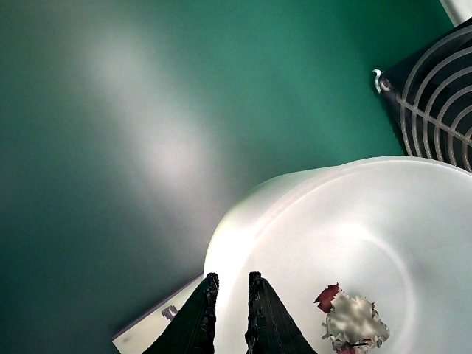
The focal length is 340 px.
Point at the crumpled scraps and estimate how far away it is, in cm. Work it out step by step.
Position in the image: (347, 316)
Opposite edges: (350, 344), (367, 297)
Span in the image = √((367 - 350)² + (344 - 297)²) = 50 px
True span ≈ 1.6 cm
Distance = focal length × true span / span in the image = 340 × 1.6 / 50 = 10.9 cm
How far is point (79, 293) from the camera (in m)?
0.173
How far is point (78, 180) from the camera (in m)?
0.174
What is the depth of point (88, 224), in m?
0.174
